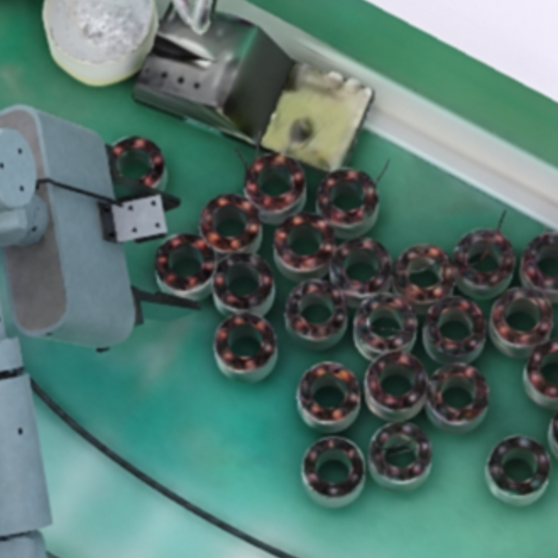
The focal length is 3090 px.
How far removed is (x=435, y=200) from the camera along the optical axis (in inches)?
89.66

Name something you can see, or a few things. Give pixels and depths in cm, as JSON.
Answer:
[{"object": "black soldering iron stand", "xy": [247, 73], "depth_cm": 223.9}, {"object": "stator", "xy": [185, 249], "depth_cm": 224.5}]

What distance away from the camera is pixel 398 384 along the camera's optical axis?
7.348 feet

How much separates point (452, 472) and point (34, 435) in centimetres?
40.6

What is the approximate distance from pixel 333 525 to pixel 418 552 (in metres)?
0.06

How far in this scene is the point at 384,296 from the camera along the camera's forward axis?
2.23 meters

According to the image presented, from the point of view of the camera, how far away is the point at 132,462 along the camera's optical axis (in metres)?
2.23

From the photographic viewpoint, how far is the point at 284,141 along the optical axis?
227.6 centimetres

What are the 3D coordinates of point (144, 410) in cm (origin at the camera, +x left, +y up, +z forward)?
(9.7, -9.5, 223.7)

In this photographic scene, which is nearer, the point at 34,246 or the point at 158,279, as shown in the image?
the point at 34,246

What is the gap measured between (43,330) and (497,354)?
37.5 centimetres

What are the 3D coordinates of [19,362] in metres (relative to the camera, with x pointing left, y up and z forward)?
(0.162, -0.052, 1.928)

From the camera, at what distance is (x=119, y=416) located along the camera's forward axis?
223.6 cm

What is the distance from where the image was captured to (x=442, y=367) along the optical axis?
2209mm

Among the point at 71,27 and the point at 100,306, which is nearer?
the point at 100,306

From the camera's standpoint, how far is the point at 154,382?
88.29 inches

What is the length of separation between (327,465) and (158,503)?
0.12m

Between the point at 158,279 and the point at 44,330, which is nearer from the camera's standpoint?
the point at 44,330
